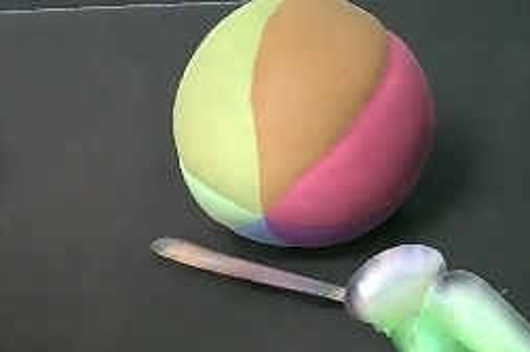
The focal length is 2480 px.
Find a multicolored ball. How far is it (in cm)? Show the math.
Location: (303, 135)
Edge pixels: (173, 123), (434, 123)
Span in the image = 434 - 173 = 261 px
True span ≈ 10.9 cm
Depth = focal length * true span / span in the image = 2480 * 10.9 / 261 = 103.6 cm
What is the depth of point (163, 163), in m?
1.176
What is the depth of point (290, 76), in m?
1.015
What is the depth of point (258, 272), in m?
1.054
